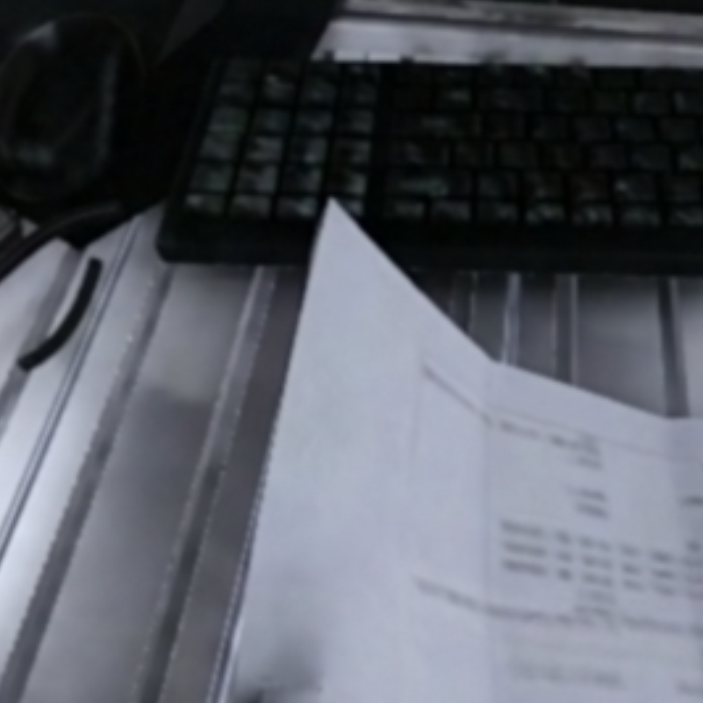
Q1. Say the depth of the black computer mouse seen at [96, 67]. Report lengths in centimeters.
A1. About 30.2cm.

Q2. Estimate how far from the lens the spot at pixel [575, 670] is. Report lengths in centimeters.
A2. About 15.4cm.

Q3. How far into the scene is the spot at pixel [369, 538], counting from the camera? Report lengths in centimeters.
A3. About 12.7cm.

Q4. How far is the spot at pixel [430, 119] from me, looking through this camera? Report lengths in centimeters.
A4. About 29.5cm.

Q5. Depth to the spot at pixel [225, 180], please. Report lengths in centimeters.
A5. About 27.5cm.

Q6. how far between the spot at pixel [369, 538] and the black computer mouse seen at [96, 67]
Report lengths in centimeters.
A6. About 25.6cm.

Q7. Please report the distance between the lens and the spot at pixel [285, 469]. Report lengths in centimeters.
A7. About 11.4cm.

